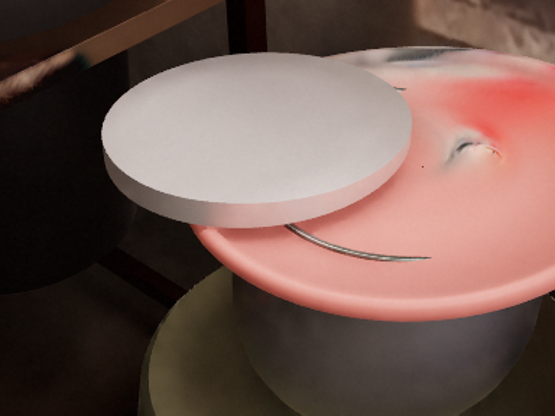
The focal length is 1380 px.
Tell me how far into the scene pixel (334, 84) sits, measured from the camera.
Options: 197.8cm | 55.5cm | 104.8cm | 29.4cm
104.8cm
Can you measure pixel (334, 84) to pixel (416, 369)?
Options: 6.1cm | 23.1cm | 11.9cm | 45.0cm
23.1cm
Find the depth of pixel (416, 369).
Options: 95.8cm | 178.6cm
95.8cm
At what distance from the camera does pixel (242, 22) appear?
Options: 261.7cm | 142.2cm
142.2cm
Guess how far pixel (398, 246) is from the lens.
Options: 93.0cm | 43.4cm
93.0cm
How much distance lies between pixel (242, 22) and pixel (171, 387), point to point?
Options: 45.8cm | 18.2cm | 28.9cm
45.8cm
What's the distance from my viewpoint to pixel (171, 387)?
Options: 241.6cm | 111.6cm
111.6cm
